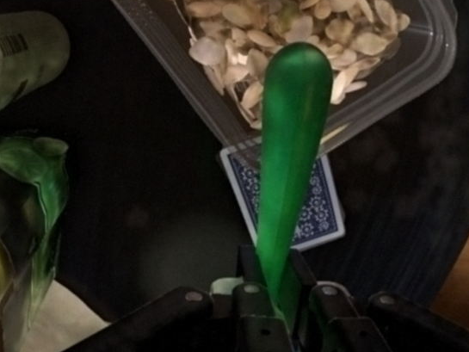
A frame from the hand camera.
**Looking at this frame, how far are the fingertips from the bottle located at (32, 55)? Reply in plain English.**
Distance from the fingertips to the bottle located at (32, 55): 14.6 centimeters.

